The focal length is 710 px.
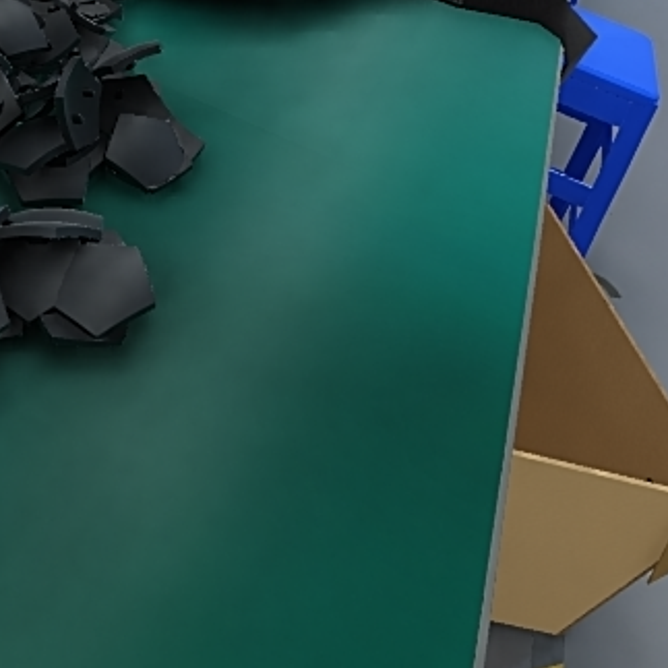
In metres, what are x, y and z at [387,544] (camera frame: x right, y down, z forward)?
(0.008, 0.034, 0.120)

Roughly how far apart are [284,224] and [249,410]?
5.4 cm

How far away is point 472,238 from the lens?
0.185 m

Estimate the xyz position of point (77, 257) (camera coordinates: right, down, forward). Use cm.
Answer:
(-4.8, -1.4, 12.6)

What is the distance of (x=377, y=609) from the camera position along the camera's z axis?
11.3cm

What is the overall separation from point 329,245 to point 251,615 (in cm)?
8.6

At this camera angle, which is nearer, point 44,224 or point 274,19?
point 44,224

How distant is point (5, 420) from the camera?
11.2 cm

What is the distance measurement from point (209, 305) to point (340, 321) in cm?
2.8

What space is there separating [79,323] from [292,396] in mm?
41

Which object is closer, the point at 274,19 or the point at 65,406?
the point at 65,406

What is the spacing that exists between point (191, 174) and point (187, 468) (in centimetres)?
7.9

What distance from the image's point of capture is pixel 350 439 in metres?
0.131

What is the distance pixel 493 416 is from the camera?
14.6 cm

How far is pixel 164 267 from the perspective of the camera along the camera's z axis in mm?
144

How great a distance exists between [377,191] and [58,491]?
113mm

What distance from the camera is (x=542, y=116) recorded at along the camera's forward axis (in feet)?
0.821

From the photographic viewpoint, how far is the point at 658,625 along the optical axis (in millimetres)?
1004

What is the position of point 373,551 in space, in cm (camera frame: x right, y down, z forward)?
(0.6, 3.4, 11.9)

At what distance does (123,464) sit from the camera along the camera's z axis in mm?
114
